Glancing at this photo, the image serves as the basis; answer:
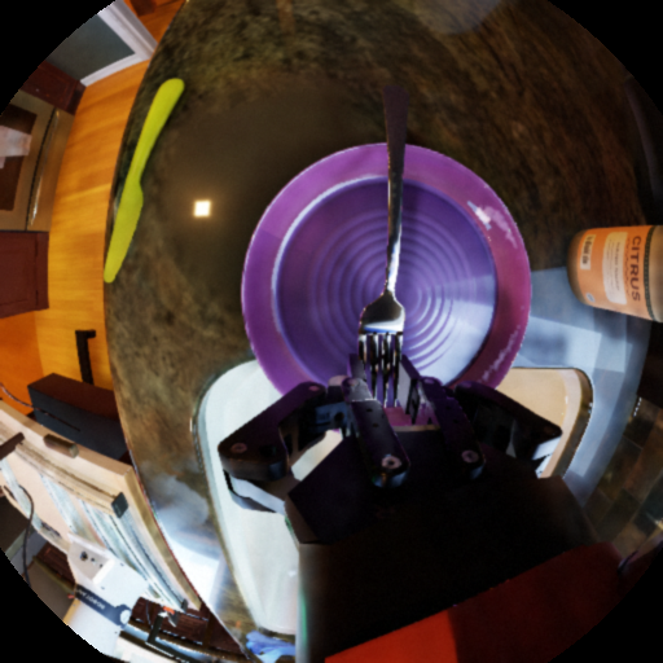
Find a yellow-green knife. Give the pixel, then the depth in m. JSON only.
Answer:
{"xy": [115, 251], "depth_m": 0.154}

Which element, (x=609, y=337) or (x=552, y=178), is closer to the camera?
(x=552, y=178)

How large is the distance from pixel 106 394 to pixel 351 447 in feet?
3.396

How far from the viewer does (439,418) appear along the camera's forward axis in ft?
0.295

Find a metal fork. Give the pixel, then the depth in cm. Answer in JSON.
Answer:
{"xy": [390, 315], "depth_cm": 15.1}

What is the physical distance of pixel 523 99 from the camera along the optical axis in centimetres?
13.3

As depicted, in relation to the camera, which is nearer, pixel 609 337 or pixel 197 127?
pixel 197 127

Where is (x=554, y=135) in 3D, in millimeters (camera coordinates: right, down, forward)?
(201, -177, 140)

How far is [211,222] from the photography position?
0.514 feet

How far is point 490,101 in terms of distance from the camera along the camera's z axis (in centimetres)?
13.6

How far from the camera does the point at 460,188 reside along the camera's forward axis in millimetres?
144

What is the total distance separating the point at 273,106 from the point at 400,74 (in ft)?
0.322

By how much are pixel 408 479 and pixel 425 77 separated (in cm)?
25.0

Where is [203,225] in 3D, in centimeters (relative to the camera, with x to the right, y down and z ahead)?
(-8.4, -7.0, 15.7)

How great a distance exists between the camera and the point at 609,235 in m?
0.115

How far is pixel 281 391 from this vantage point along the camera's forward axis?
157mm

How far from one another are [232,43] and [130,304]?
9.11 inches

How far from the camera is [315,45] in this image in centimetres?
12.6

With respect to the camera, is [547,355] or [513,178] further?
[547,355]
